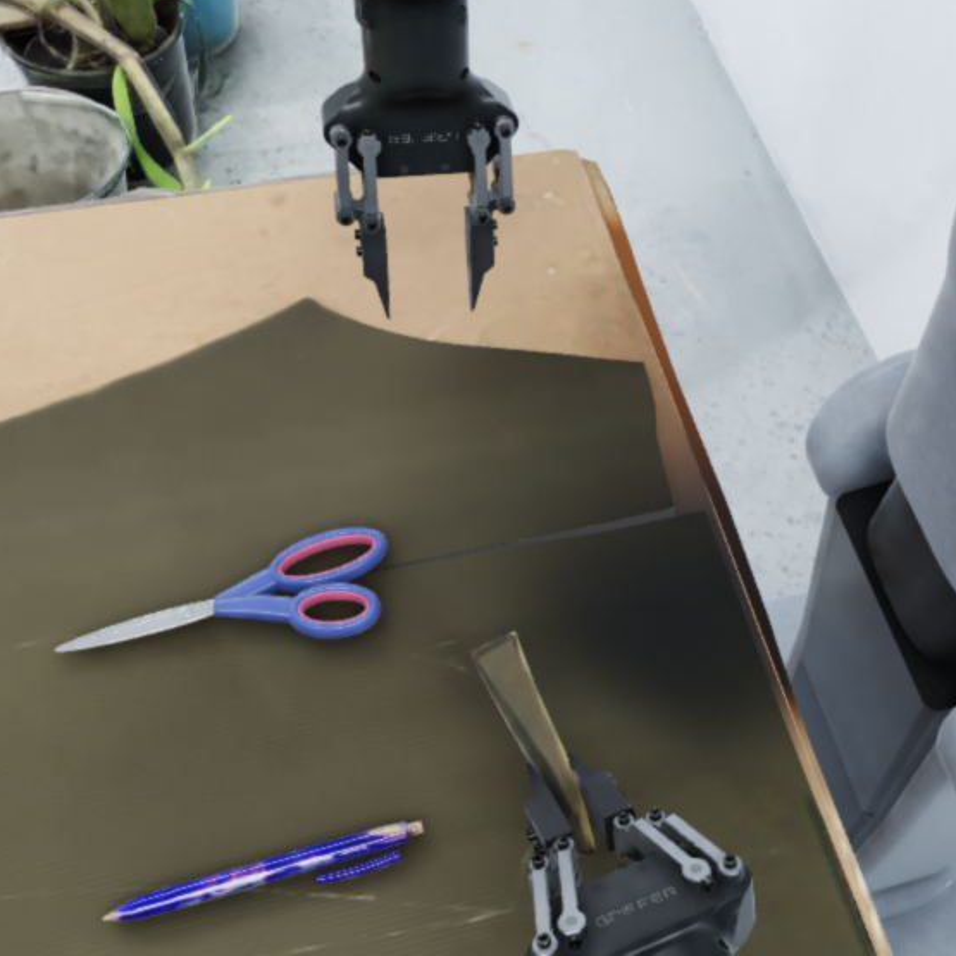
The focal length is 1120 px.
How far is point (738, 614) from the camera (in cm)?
66.4
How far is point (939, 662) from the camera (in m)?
0.676
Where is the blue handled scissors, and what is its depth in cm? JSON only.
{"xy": [314, 586], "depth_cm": 63.3}
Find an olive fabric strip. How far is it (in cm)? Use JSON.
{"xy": [553, 760], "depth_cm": 51.0}
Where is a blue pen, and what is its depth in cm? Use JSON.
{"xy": [214, 887], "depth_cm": 54.2}
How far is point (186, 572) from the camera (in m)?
0.641
